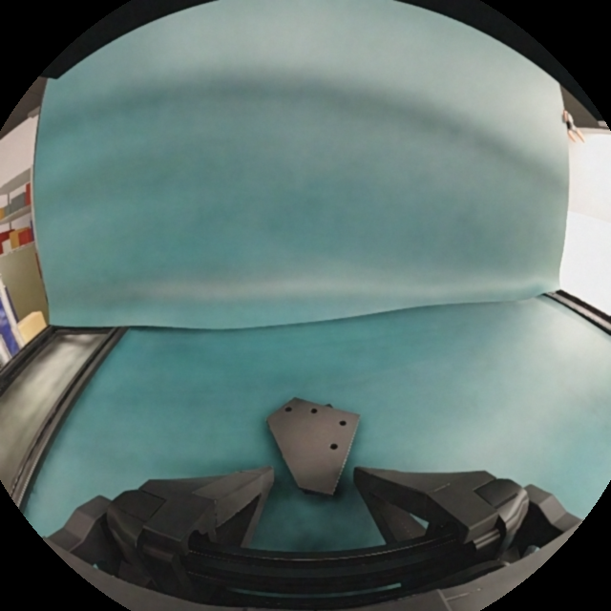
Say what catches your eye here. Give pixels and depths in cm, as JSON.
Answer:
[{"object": "plate", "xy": [311, 435], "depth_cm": 13.9}]

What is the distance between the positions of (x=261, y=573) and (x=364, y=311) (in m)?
0.306

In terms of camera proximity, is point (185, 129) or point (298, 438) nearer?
point (298, 438)

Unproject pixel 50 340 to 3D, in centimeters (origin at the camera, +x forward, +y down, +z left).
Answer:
(21.8, 5.3, 38.8)

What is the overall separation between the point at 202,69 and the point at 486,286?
58.4 centimetres

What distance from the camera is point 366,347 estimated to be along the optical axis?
0.249 meters

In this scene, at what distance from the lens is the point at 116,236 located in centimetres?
24.3

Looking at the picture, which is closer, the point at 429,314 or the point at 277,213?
the point at 277,213

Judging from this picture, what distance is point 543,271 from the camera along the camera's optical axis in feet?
1.361

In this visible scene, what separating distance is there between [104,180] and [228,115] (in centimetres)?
18.2

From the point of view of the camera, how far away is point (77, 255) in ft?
0.752

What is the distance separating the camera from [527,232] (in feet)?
1.232

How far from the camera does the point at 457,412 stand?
0.509 ft

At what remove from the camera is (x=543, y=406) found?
13.6 centimetres

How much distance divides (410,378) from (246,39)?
455 millimetres

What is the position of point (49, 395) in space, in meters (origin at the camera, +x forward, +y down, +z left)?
(0.136, 0.094, 0.266)

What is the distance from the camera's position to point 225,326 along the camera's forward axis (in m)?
0.275

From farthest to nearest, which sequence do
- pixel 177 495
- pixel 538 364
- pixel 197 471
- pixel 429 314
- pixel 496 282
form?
1. pixel 496 282
2. pixel 429 314
3. pixel 538 364
4. pixel 197 471
5. pixel 177 495
